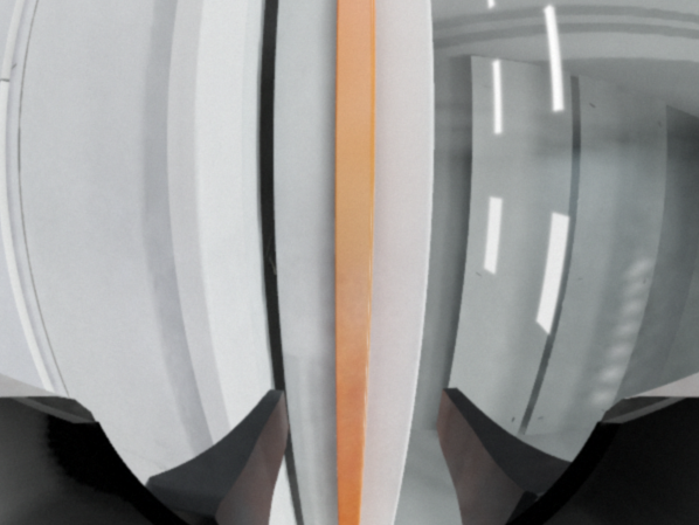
Estimate how far the spot at column 305, row 200 lies from the spot at column 167, row 28 in the physical scene.
Options: 7.7 cm | 14.5 cm
Answer:
14.5 cm
Tell me the distance from the viewpoint to the spot at column 189, row 264.
Options: 11.4 cm | 17.3 cm
Answer:
17.3 cm
From this vantage point, how far off is the spot at column 6, row 188?
Options: 19.0 cm | 9.0 cm
Answer:
19.0 cm
Say how far the spot at column 247, row 387 is from the spot at column 278, row 505.
Options: 6.7 cm | 10.0 cm | 15.0 cm
Answer:
15.0 cm
How much distance separates the camera from the spot at column 305, row 200?
Options: 43.2 cm | 87.7 cm | 10.5 cm | 21.3 cm
Answer:
21.3 cm
